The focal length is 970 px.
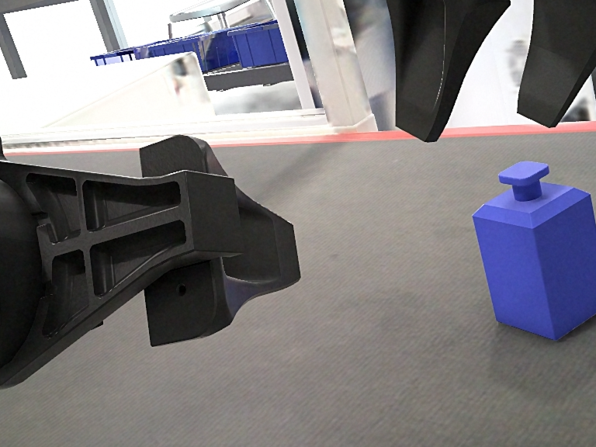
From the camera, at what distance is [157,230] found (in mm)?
237

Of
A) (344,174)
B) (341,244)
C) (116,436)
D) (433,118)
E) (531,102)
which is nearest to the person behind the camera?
(433,118)

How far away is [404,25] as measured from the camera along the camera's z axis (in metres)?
0.409

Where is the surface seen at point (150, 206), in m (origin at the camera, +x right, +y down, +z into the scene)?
(-0.037, -0.004, 0.242)

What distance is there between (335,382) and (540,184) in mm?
160

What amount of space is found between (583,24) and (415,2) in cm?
10.1

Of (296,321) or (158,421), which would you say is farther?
(296,321)

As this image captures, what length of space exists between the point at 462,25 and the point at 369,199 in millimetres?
433

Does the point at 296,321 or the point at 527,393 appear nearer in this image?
the point at 527,393

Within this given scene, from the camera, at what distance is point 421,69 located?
414mm

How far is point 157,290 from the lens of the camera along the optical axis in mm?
261

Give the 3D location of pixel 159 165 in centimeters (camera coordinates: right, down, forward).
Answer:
(-3.8, -1.6, 26.6)

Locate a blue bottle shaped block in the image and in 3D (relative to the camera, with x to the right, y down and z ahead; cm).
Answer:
(549, 281), at (13.3, 3.1, 51.6)

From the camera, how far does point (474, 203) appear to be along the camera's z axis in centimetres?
73.9

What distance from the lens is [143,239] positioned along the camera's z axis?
0.793 feet

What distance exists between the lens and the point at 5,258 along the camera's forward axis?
0.247m

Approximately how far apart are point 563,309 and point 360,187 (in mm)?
339

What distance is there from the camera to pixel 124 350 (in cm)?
66.9
